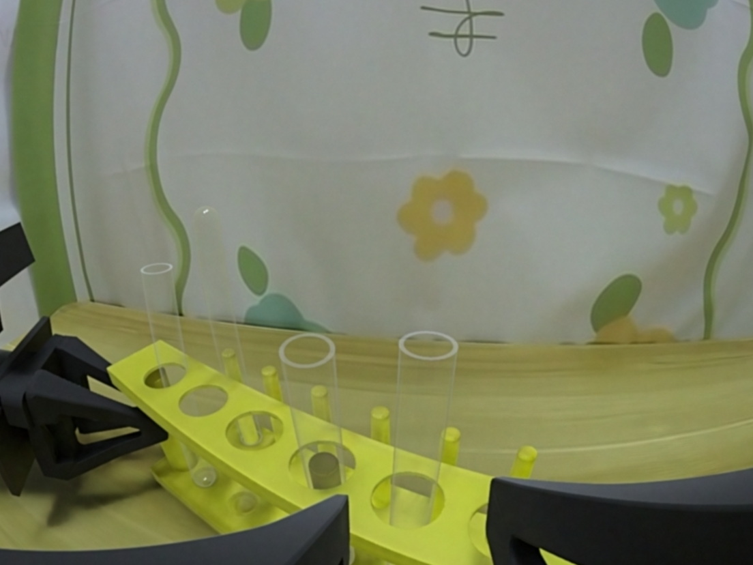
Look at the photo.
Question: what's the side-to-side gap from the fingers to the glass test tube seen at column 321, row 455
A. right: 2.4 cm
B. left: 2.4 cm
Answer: B.

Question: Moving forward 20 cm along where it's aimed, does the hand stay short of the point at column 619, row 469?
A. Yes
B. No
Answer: B.

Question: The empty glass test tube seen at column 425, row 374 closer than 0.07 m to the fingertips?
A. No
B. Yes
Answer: B.

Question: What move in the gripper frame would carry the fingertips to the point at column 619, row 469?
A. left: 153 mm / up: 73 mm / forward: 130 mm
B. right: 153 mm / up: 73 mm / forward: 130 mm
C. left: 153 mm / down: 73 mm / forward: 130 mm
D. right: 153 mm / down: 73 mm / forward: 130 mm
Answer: D.

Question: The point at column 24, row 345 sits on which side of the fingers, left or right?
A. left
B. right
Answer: A.

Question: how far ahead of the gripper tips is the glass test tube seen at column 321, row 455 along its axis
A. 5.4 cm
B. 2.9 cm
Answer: B.

